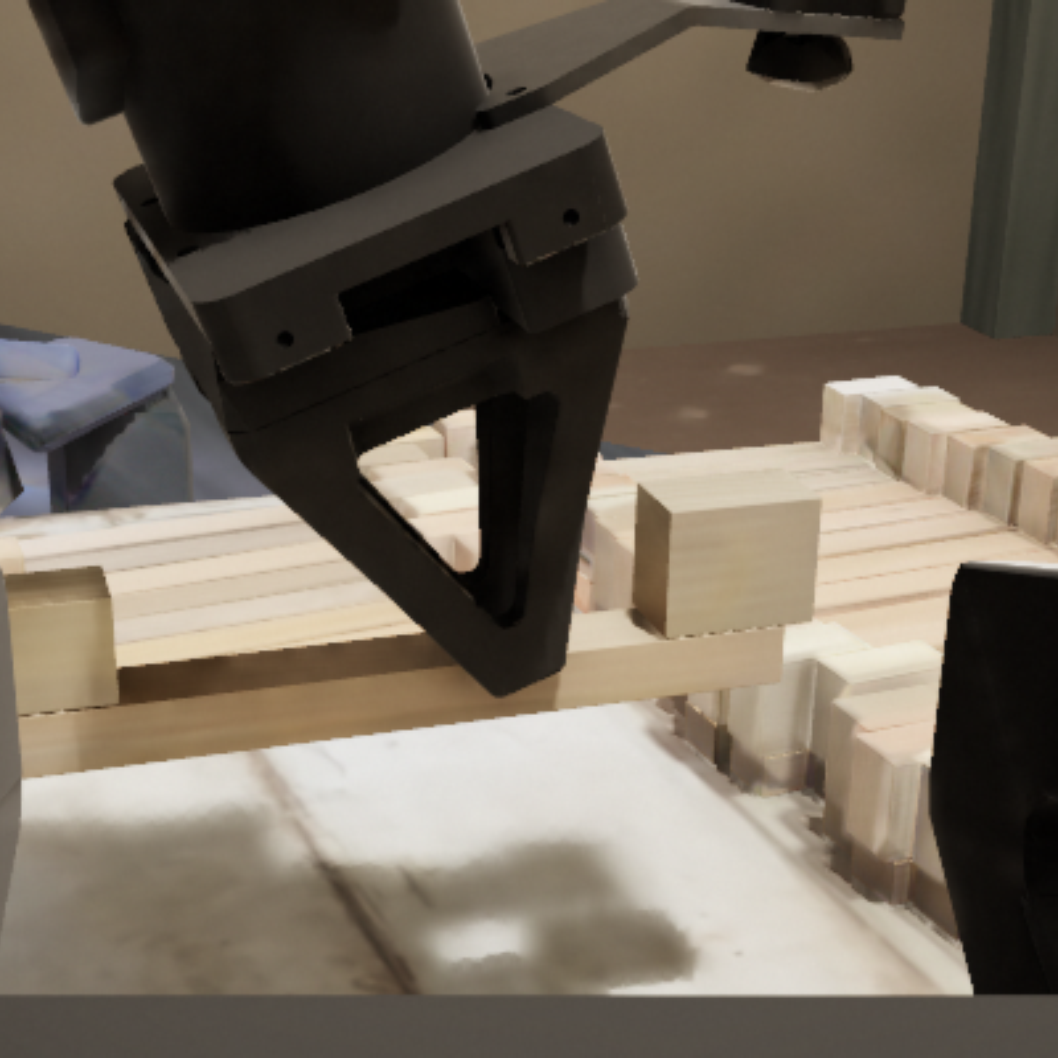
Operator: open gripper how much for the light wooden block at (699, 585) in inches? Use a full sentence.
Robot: Measured across, the light wooden block at (699, 585) comes to 1.4 inches.
